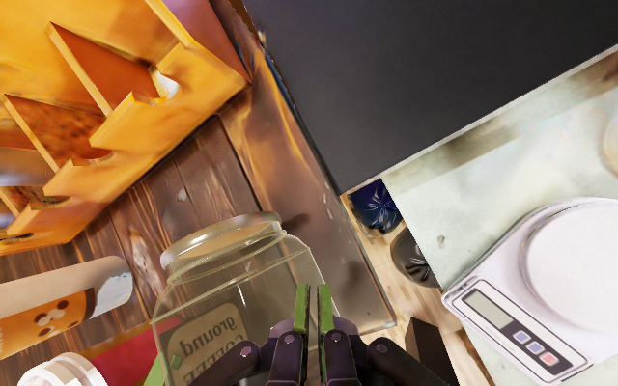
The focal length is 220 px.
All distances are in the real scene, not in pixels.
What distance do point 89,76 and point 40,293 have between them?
0.26 metres

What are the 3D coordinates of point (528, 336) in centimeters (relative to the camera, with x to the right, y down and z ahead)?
(26.1, 17.1, 26.1)

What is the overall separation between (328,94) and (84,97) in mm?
323

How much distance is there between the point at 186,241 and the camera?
0.495 feet

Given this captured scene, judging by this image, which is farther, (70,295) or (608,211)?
(70,295)

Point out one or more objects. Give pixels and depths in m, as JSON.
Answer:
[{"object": "white bottle", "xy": [42, 316], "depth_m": 0.253}]

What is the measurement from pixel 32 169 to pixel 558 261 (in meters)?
0.63

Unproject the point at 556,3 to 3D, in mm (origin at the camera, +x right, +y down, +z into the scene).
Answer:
(199, -153, 176)

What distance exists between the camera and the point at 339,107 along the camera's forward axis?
23.7 centimetres

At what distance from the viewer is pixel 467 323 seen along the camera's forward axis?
286 millimetres

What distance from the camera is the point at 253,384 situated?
3.61 inches

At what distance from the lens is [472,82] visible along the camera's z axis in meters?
0.20

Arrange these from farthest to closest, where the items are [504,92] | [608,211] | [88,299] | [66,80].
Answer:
1. [88,299]
2. [66,80]
3. [608,211]
4. [504,92]

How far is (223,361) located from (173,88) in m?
0.30

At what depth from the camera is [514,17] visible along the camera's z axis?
18.5 centimetres

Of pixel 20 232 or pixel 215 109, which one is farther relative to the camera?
pixel 20 232

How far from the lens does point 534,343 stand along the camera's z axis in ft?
0.85

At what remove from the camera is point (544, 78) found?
7.10 inches
